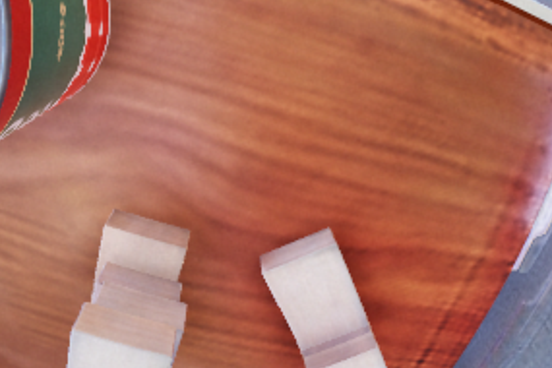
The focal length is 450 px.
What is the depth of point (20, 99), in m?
0.091
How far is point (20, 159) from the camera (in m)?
0.162
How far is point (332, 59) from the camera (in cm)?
15.2
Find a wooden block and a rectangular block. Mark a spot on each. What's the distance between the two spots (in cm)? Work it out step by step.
Wooden block: at (339, 349), depth ≈ 16.1 cm
Rectangular block: at (157, 245), depth ≈ 15.6 cm
Offset across the image ≈ 8.2 cm
Depth offset = 16.1 - 15.6 = 0.5 cm
Total distance = sqrt(offset across the image^2 + depth offset^2) = sqrt(8.2^2 + 0.5^2) = 8.2 cm
